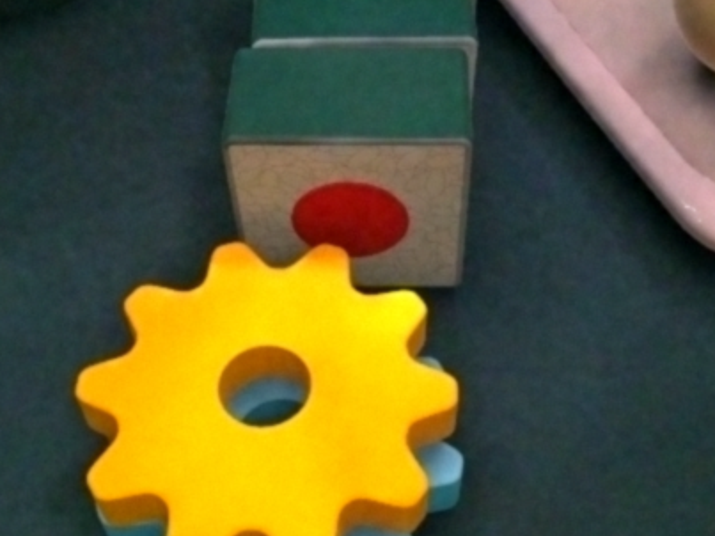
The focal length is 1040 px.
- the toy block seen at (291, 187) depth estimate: 0.158m.
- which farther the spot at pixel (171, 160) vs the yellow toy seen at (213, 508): The spot at pixel (171, 160).
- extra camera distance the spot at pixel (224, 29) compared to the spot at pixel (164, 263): 0.038m.
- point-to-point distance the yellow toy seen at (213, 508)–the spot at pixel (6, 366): 0.055m.
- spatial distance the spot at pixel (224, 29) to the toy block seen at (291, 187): 0.077m.
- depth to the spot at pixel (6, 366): 0.171m.
